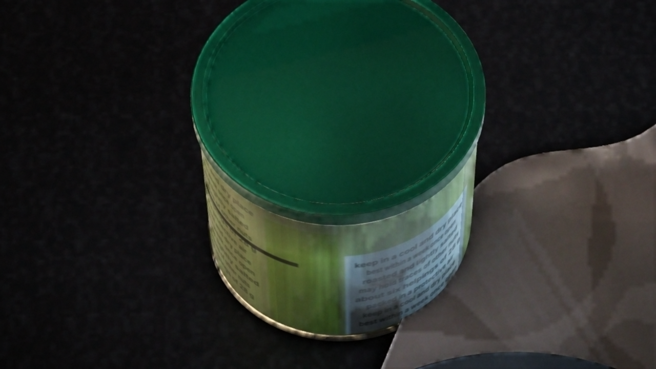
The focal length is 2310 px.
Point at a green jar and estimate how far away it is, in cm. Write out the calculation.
Location: (375, 167)
Edge pixels: (203, 170), (475, 170)
Size in pixels = 475 − 203 = 272 px
Actual size ≈ 8.0 cm
Distance from the camera = focal length × actual size ÷ size in pixels = 2310 × 8.0 ÷ 272 = 67.9 cm
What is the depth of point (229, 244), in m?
0.70
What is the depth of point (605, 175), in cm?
73.3
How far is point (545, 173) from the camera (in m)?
0.73
